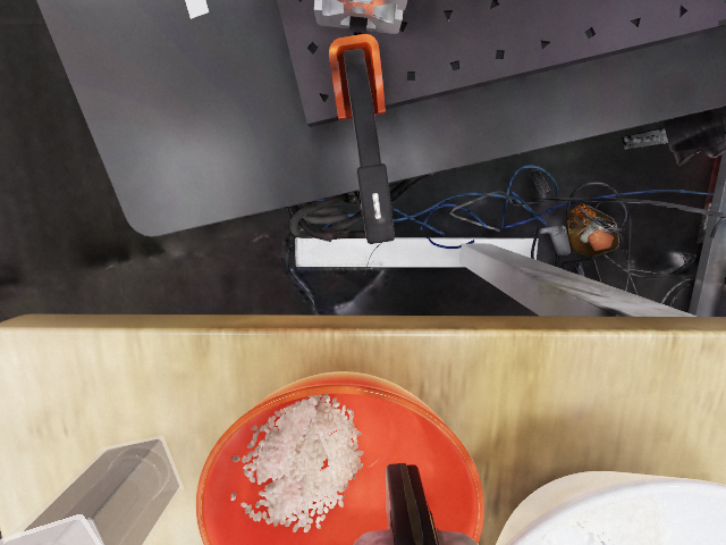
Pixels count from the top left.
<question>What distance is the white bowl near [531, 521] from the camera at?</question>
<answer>about 5.6in</answer>
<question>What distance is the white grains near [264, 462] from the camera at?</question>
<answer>about 6.3in</answer>
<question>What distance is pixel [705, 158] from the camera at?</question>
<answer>about 35.7in</answer>
